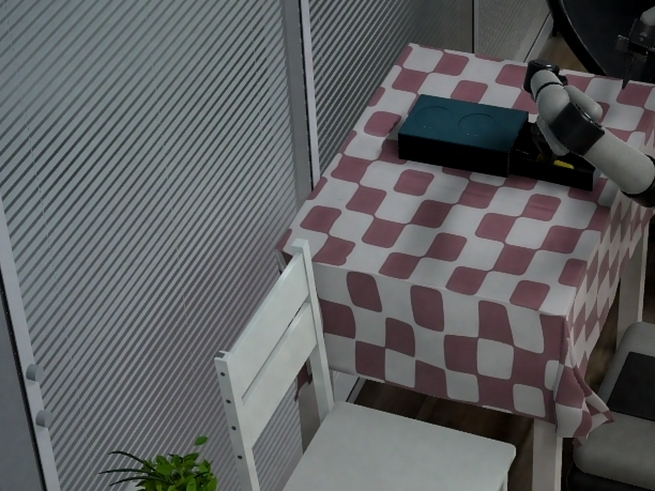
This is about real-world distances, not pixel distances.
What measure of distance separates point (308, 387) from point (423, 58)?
0.828 meters

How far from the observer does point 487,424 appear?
4.256 m

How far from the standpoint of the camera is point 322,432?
11.993 feet

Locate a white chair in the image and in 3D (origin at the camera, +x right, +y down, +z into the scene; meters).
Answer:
(346, 458), at (0.037, 0.426, 3.595)

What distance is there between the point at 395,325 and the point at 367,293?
8.6 centimetres

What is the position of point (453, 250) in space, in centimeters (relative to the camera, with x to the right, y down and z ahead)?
(24.9, 1.1, 356.9)

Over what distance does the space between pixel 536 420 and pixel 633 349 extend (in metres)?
0.589

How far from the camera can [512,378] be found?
11.552 feet

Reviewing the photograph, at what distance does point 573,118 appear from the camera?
325.0 centimetres

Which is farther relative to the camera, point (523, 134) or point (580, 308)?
point (523, 134)

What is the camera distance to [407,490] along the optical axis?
3519 millimetres

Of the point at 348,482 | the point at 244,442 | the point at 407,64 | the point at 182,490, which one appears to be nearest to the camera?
the point at 182,490

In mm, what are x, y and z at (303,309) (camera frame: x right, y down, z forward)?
(-47, 125, 3512)

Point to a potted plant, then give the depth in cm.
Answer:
(167, 490), 288.3 cm

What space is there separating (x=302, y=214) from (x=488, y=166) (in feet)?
1.323

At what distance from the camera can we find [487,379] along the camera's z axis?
3545 mm

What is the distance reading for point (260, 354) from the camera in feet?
10.962

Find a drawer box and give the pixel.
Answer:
[490,129]

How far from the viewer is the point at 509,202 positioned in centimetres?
367.8

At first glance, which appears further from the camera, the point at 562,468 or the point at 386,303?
the point at 562,468
